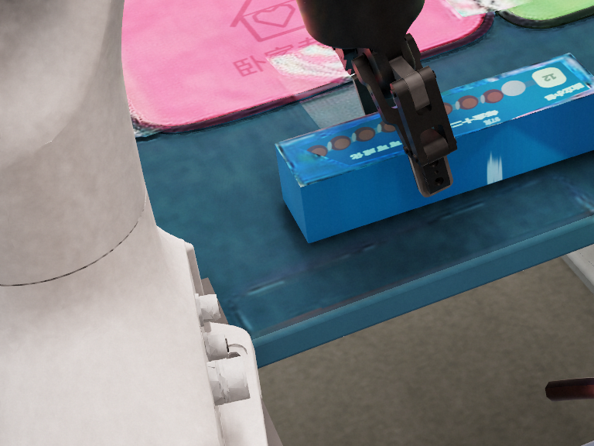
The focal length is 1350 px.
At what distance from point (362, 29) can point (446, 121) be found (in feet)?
0.239

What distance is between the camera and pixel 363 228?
0.877 metres

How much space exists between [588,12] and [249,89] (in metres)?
0.267

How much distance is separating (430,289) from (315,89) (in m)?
0.216

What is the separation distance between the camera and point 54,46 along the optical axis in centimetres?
58.3

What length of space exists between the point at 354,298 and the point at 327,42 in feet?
0.521

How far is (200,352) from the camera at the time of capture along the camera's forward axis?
678mm

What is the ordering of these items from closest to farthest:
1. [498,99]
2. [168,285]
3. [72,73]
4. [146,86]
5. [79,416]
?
[72,73], [79,416], [168,285], [498,99], [146,86]

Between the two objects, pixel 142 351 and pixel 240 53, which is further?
pixel 240 53

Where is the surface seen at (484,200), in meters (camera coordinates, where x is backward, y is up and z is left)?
(-0.884, 0.014, -0.123)

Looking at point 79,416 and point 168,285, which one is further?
point 168,285

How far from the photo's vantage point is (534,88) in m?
0.890

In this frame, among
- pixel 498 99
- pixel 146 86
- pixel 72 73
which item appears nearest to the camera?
pixel 72 73

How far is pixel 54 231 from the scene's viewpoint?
617 mm

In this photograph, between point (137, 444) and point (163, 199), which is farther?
point (163, 199)

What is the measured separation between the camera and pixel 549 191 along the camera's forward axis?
2.901ft

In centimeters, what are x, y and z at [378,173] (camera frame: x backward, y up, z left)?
(-85.5, 3.1, -5.2)

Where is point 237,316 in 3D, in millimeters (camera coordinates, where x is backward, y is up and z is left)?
(-828, -57, 36)

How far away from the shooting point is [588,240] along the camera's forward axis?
875mm

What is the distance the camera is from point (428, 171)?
0.826 m

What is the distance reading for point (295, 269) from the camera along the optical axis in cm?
85.5

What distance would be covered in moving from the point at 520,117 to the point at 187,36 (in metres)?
0.316

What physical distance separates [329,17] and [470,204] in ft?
0.595
